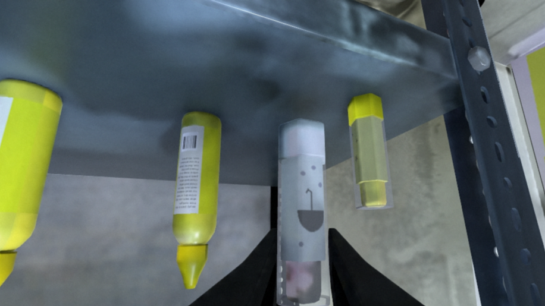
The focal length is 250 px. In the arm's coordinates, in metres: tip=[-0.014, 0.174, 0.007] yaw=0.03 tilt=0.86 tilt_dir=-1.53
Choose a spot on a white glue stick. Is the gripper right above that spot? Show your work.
White glue stick: pixel (291, 135)
Spot straight below the gripper: (301, 167)
Error right in the image ≈ -0.004 m
Error up in the image ≈ 0.019 m
Image right, in the arm's axes = (cos(yaw), sin(yaw)) = (cos(0.03), sin(0.03)) = (1.000, 0.030)
Image up, in the arm's axes = (-sin(yaw), cos(yaw)) = (-0.030, 1.000)
Move = error right · image right + error up · image up = -0.004 · (1.000, 0.030) + 0.019 · (-0.030, 1.000) = (-0.005, 0.019) m
Target = tip + move = (-0.014, 0.174) + (-0.005, 0.019) = (-0.019, 0.193) m
Length of the move = √((-0.005)² + 0.019²) = 0.01965 m
Lined up (within 0.02 m)? 0.01965 < 0.02, so yes
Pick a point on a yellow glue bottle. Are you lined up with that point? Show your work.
Yellow glue bottle: pixel (190, 189)
Spot straight below the gripper: (301, 167)
Error right in the image ≈ -0.075 m
Error up in the image ≈ -0.043 m
Image right, in the arm's axes = (cos(yaw), sin(yaw)) = (cos(0.03), sin(0.03)) = (1.000, 0.030)
Image up, in the arm's axes = (-sin(yaw), cos(yaw)) = (-0.030, 1.000)
Move = error right · image right + error up · image up = -0.075 · (1.000, 0.030) + (-0.043) · (-0.030, 1.000) = (-0.074, -0.045) m
Target = tip + move = (-0.014, 0.174) + (-0.074, -0.045) = (-0.088, 0.129) m
Length of the move = √((-0.074)² + (-0.045)²) = 0.087 m
Lined up (within 0.02 m)? 0.087 ≥ 0.02, so no
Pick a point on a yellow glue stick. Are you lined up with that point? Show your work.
Yellow glue stick: pixel (362, 105)
Spot straight below the gripper: (301, 167)
Error right in the image ≈ 0.041 m
Error up in the image ≈ -0.030 m (as if seen from straight overhead; perspective puts the point's pixel above the landing spot)
Image right, in the arm's axes = (cos(yaw), sin(yaw)) = (cos(0.03), sin(0.03)) = (1.000, 0.030)
Image up, in the arm's axes = (-sin(yaw), cos(yaw)) = (-0.030, 1.000)
Move = error right · image right + error up · image up = 0.041 · (1.000, 0.030) + (-0.030) · (-0.030, 1.000) = (0.042, -0.029) m
Target = tip + move = (-0.014, 0.174) + (0.042, -0.029) = (0.028, 0.145) m
Length of the move = √(0.042² + (-0.029)²) = 0.051 m
Lined up (within 0.02 m)? 0.051 ≥ 0.02, so no
